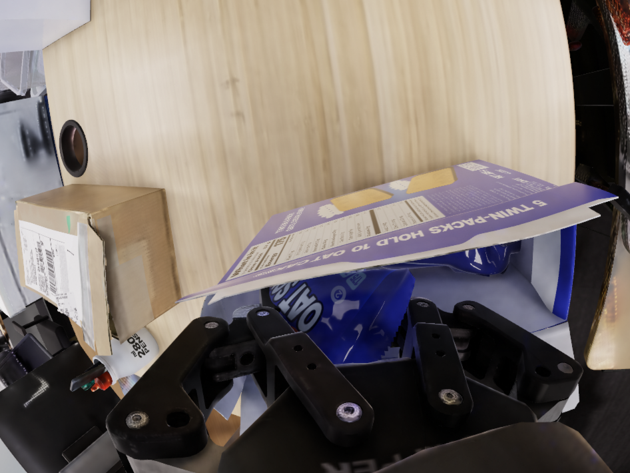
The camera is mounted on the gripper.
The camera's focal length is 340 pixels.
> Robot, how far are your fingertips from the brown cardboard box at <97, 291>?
10.1 in.
